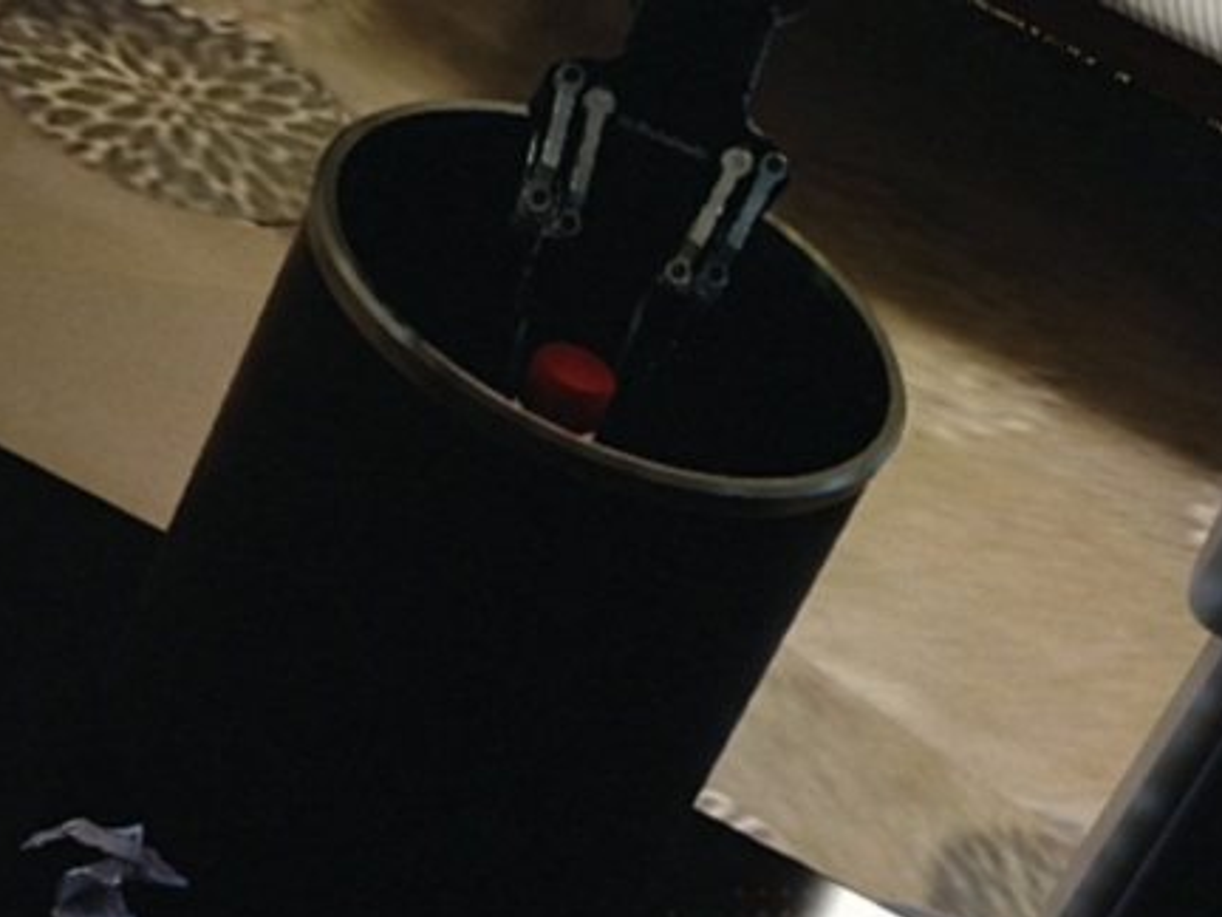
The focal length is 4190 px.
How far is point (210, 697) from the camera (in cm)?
148.3
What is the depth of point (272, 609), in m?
1.453
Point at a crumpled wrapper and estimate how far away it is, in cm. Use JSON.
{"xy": [86, 907], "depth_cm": 146.4}
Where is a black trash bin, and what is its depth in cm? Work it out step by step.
Location: (496, 655)
Edges: (209, 435), (763, 676)
Apparent span = sqrt((763 - 209)^2 + (676 - 435)^2) = 604 px
True span: about 21.4 cm
Depth = focal length * true span / apparent span = 4190 * 21.4 / 604 = 148.5 cm
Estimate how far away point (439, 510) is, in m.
1.404
